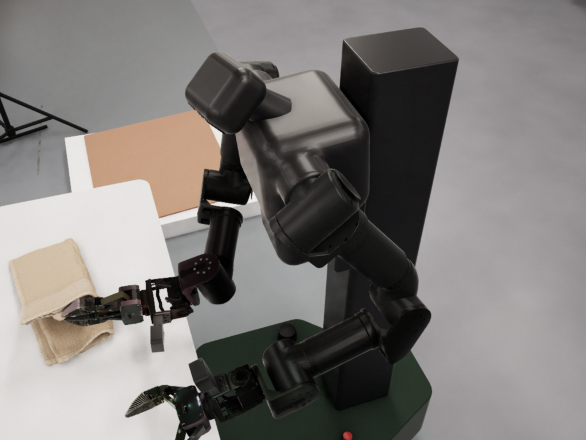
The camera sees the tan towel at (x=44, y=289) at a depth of 1.53 m.
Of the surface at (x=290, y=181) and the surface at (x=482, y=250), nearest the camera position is the surface at (x=290, y=181).
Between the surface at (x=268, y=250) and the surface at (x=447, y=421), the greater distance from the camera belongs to the surface at (x=268, y=250).
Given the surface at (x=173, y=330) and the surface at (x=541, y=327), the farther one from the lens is the surface at (x=541, y=327).
